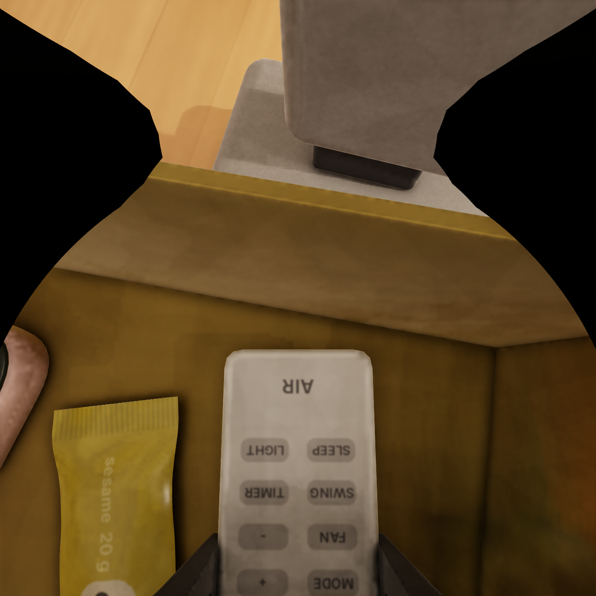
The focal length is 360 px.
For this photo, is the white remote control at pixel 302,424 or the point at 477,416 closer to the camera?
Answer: The white remote control at pixel 302,424
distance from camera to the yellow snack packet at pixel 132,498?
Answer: 5.5 inches
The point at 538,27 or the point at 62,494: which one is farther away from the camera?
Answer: The point at 538,27
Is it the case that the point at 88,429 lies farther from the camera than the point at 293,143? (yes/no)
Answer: No
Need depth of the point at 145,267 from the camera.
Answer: 5.3 inches
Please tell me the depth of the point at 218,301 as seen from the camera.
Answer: 6.7 inches
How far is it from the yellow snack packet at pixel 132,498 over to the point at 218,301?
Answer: 3.4 inches
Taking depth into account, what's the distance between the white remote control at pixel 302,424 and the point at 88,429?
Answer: 3.9 inches
